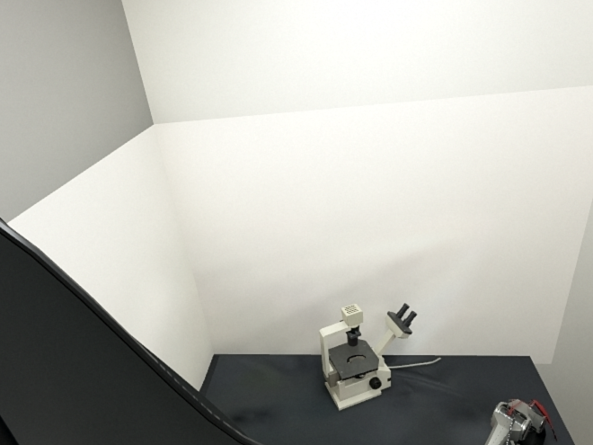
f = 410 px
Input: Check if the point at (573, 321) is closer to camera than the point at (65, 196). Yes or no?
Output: no
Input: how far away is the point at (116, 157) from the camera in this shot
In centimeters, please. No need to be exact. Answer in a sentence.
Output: The distance between the camera and the point at (116, 157) comes out to 129 cm.
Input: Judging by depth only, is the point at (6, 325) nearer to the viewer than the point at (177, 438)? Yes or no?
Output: yes
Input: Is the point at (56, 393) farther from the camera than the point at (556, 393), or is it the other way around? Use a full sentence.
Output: Comparing the point at (556, 393) and the point at (56, 393), the more distant object is the point at (556, 393).
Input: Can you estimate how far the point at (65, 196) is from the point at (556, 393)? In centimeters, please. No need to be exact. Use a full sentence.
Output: The straight-line distance between the point at (556, 393) and the point at (65, 196) is 227 cm.
